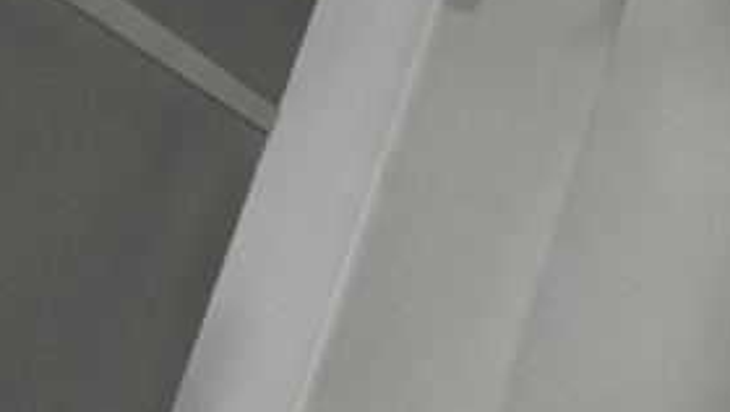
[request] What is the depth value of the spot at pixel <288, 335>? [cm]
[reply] about 17.1 cm
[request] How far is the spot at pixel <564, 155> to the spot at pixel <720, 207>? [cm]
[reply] about 3.5 cm
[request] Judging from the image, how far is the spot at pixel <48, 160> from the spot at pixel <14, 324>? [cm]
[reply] about 1.9 cm
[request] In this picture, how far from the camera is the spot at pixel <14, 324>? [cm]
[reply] about 13.9 cm
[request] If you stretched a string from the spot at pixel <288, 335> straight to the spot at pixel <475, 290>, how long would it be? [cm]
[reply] about 6.0 cm
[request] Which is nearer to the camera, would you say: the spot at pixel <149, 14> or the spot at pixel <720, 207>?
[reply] the spot at pixel <149, 14>
